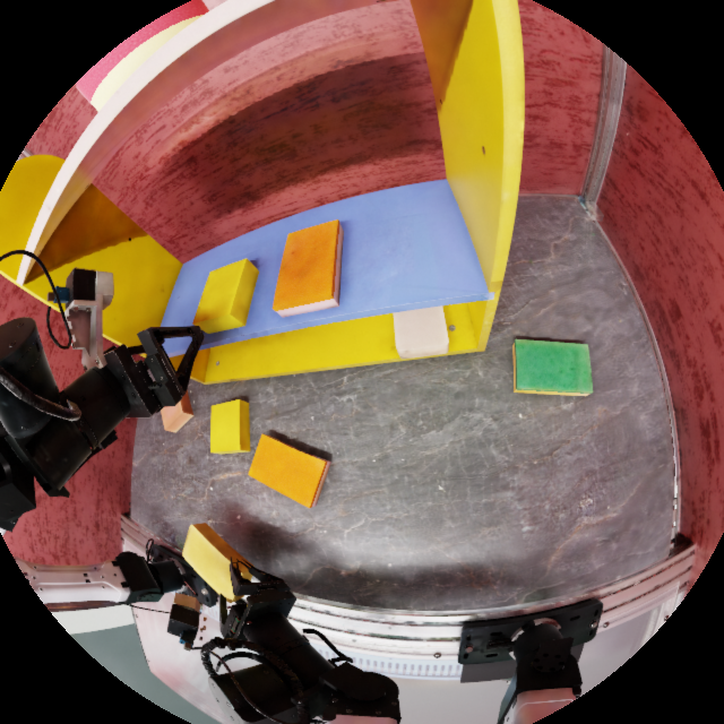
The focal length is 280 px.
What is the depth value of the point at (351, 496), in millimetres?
342 mm.
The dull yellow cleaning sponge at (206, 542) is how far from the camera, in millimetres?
279 mm.
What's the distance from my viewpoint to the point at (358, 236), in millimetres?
306 mm.
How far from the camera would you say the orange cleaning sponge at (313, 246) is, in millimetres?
291 mm.
